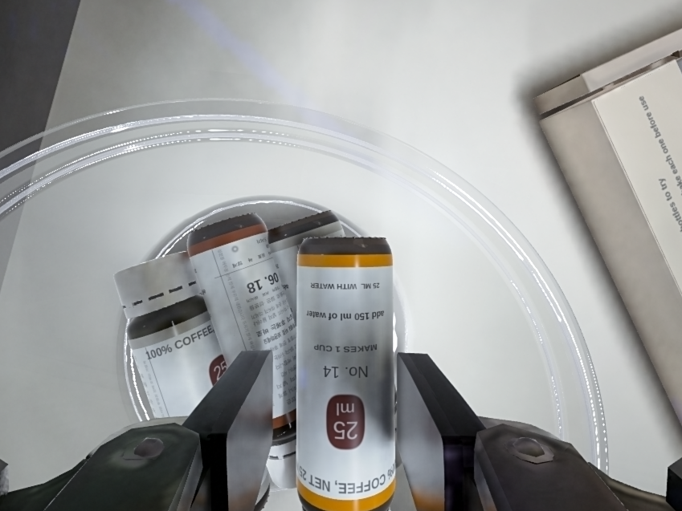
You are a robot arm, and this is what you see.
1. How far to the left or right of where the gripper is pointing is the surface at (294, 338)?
left by 0.5 inches
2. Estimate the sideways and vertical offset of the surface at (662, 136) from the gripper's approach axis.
right by 4.1 inches / up by 2.7 inches
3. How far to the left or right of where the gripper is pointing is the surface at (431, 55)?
right by 1.4 inches
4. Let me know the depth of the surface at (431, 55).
5.4 inches
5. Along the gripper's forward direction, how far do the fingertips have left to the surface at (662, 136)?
1.1 inches
